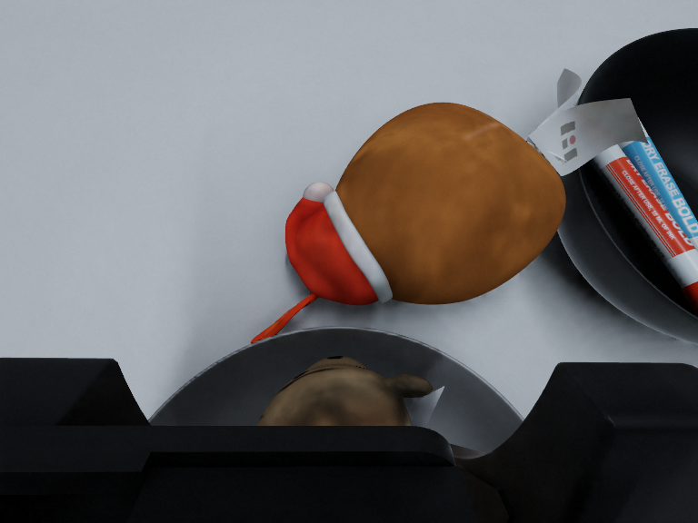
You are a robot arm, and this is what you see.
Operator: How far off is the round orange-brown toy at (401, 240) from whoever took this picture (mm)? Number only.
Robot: 165
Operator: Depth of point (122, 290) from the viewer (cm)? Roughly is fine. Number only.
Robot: 23
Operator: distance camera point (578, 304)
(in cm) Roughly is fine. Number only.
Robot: 24
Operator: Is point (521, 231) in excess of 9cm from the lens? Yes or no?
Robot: yes
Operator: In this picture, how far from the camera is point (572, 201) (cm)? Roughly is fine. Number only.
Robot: 19
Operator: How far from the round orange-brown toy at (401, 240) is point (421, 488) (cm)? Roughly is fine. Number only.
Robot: 13
